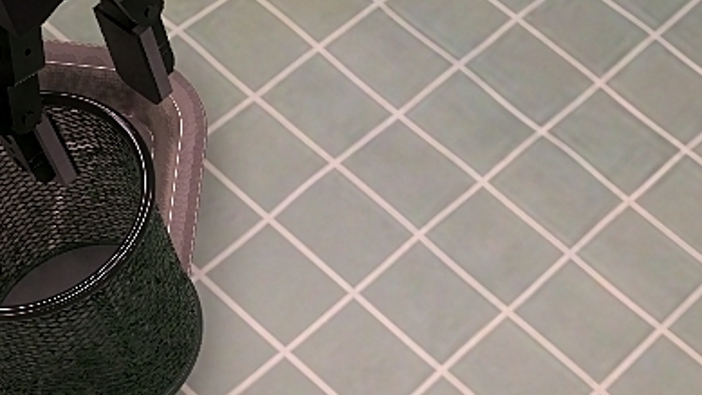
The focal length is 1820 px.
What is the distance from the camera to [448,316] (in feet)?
2.368

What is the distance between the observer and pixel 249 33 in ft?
2.595

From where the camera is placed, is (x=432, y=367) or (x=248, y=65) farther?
(x=248, y=65)

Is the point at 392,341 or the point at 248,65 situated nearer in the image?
the point at 392,341

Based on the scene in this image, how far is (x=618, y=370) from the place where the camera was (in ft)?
2.348

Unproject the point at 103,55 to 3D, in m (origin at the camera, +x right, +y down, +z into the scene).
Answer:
(-0.103, -0.059, 0.754)

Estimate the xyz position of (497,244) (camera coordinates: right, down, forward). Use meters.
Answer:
(0.059, 0.019, 0.743)

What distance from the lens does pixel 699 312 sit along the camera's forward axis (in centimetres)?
73.4

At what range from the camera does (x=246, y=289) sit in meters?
0.721

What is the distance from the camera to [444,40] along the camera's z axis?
0.799 meters

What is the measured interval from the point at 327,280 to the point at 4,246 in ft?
0.423

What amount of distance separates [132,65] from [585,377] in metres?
0.224

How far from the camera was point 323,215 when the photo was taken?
74.3cm

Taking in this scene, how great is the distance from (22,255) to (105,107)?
0.378 ft

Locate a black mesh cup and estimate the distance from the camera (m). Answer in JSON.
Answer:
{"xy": [71, 367], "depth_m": 0.623}

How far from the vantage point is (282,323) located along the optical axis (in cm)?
71.3

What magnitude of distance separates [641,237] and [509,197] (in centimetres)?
5.6

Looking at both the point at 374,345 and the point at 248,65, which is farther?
the point at 248,65
